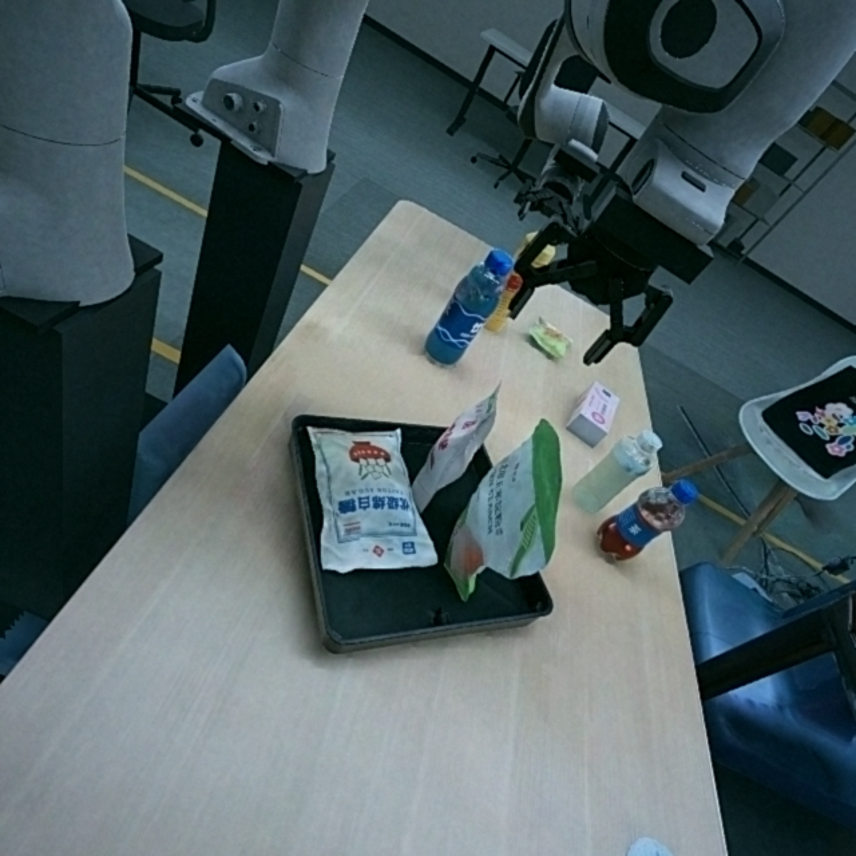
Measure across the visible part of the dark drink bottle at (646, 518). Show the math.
Real size ≈ 13.1 cm
Opposite edges: (603, 551), (675, 498)
Size in the image = √((675 − 603)² + (551 − 498)²) = 89 px
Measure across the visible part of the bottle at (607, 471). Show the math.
Real size ≈ 5.1 cm
Opposite edges: (598, 462), (624, 488)
Size in the image = √((624 − 598)² + (488 − 462)²) = 37 px
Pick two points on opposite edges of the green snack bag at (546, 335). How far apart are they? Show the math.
Real size ≈ 8.3 cm
Opposite edges: (534, 326), (565, 349)
Size in the image = √((565 − 534)² + (349 − 326)²) = 39 px
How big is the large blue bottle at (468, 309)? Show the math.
Real size ≈ 17.7 cm
Opposite edges: (438, 362), (492, 270)
Size in the image = √((492 − 438)² + (362 − 270)²) = 107 px
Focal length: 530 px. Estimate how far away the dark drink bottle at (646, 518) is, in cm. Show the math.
Depth = focal length × real size / size in the image = 530 × 13.1 / 89 = 78.0 cm
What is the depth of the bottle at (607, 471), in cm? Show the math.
Depth = focal length × real size / size in the image = 530 × 5.1 / 37 = 73.1 cm
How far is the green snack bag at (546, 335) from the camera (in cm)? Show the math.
Depth = focal length × real size / size in the image = 530 × 8.3 / 39 = 112.8 cm
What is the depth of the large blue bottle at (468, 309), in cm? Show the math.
Depth = focal length × real size / size in the image = 530 × 17.7 / 107 = 87.7 cm
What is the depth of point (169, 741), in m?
0.41
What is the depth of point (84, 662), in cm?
42.2
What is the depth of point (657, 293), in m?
0.50
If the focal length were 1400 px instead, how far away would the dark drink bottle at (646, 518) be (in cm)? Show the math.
Depth = focal length × real size / size in the image = 1400 × 13.1 / 89 = 206.1 cm
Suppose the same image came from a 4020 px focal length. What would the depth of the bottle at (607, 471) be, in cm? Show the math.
Depth = focal length × real size / size in the image = 4020 × 5.1 / 37 = 554.1 cm
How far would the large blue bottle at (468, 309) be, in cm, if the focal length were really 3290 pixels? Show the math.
Depth = focal length × real size / size in the image = 3290 × 17.7 / 107 = 544.2 cm
